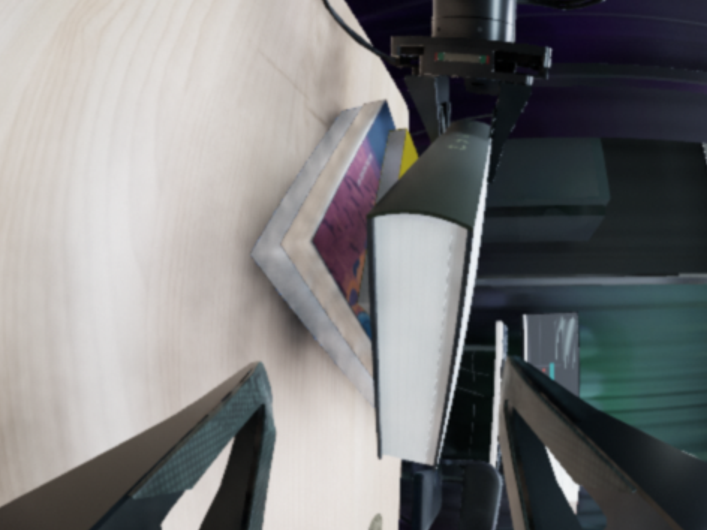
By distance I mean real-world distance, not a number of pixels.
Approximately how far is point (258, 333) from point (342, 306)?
0.166 ft

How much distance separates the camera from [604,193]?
1316mm

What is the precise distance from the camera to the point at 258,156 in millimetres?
207

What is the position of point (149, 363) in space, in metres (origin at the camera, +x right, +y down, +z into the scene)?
(-0.087, 0.039, 0.135)

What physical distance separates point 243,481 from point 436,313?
0.084 m

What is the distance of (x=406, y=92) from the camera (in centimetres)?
144.9

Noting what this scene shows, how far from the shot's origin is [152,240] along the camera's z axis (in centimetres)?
14.1

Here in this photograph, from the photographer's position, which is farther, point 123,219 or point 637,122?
point 637,122

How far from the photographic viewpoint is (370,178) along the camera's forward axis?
0.773ft

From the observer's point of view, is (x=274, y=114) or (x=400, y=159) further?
(x=400, y=159)

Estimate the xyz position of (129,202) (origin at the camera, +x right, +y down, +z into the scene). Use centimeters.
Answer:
(-9.1, -2.6, 13.0)

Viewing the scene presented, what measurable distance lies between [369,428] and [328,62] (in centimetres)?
33.9

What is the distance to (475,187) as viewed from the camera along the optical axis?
133mm

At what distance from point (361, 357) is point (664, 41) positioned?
1.867 meters

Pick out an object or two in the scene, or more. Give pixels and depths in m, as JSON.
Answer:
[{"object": "black hardcover book", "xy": [414, 211], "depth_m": 0.108}]

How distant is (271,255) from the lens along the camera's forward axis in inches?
7.63

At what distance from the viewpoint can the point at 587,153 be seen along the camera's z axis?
1368mm

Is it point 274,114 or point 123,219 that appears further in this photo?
point 274,114
